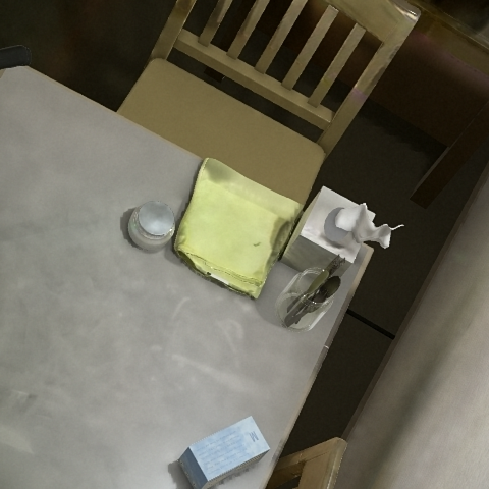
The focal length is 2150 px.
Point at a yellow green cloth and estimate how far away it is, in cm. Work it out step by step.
Location: (239, 254)
Opposite edges: (188, 206), (281, 253)
Size in the image = sqrt((281 - 188)^2 + (253 - 206)^2) = 104 px
Actual size: about 18.6 cm
Distance = focal length * actual size / size in the image = 2150 * 18.6 / 104 = 384.5 cm
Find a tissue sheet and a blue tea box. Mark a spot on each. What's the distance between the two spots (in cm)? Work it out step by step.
Tissue sheet: at (361, 217), depth: about 378.0 cm
Blue tea box: at (196, 462), depth: about 362.0 cm
Offset across the image: about 50.0 cm
Depth offset = 378.0 - 362.0 = 16.0 cm
Straight-line distance = sqrt(offset across the image^2 + depth offset^2) = sqrt(50.0^2 + 16.0^2) = 52.5 cm
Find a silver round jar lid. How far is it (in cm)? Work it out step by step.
Location: (149, 217)
Opposite edges: (136, 219), (174, 219)
Size in the image = 174 - 136 = 38 px
Actual size: about 6.7 cm
Distance = focal length * actual size / size in the image = 2150 * 6.7 / 38 = 379.1 cm
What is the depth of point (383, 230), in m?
3.794
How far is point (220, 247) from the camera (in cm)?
384.3
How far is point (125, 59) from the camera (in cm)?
482.0
